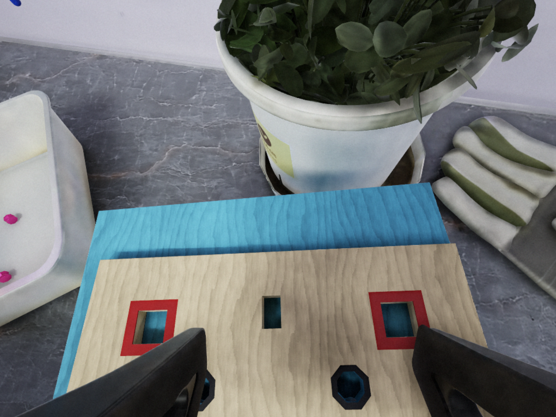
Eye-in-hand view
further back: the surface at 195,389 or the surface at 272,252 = The surface at 272,252.
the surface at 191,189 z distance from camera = 12 inches.
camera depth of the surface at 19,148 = 12 inches.
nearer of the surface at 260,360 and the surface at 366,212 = The surface at 260,360.
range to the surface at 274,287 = 4 inches.
